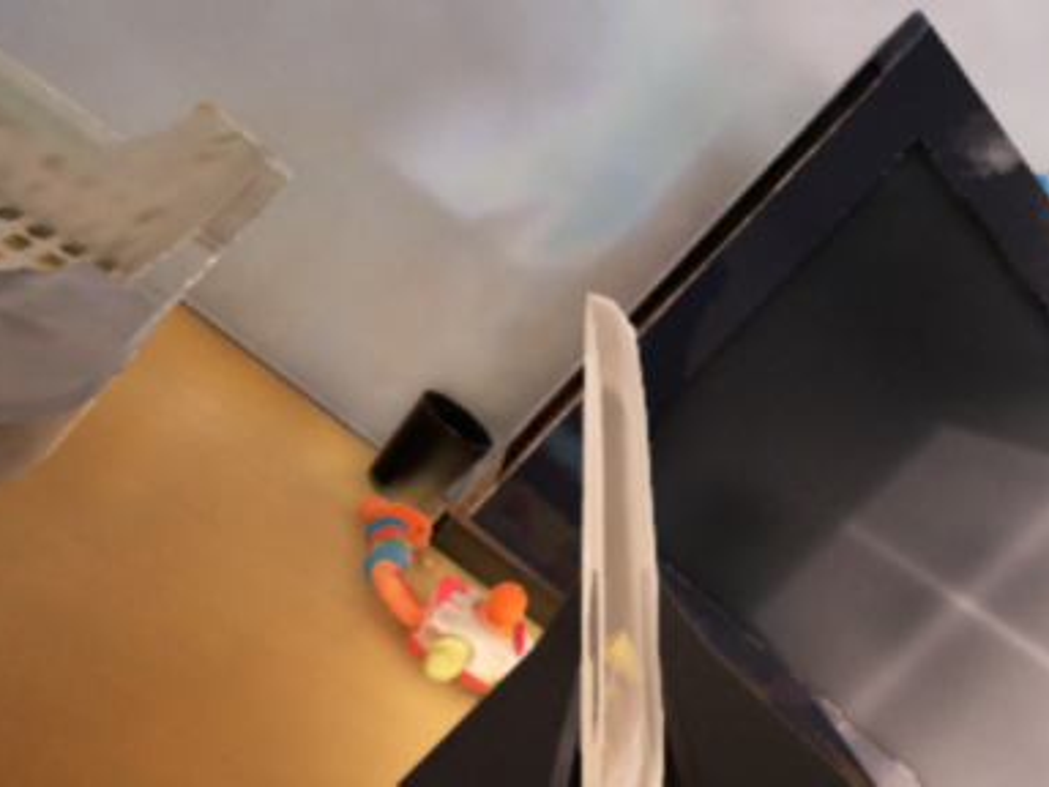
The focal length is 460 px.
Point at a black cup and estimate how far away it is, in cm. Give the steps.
Pixel: (413, 454)
Endpoints: (397, 426), (454, 483)
Apparent size = sqrt((454 - 397)^2 + (483 - 426)^2) = 81 px
Actual size: about 6.9 cm
Depth = focal length * actual size / apparent size = 460 * 6.9 / 81 = 39.2 cm
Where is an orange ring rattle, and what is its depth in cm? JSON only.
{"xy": [400, 534], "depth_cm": 33.1}
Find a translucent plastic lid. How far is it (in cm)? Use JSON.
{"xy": [616, 643], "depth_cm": 6.4}
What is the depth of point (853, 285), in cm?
39.0
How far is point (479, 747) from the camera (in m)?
0.05
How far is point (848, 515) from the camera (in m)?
0.43
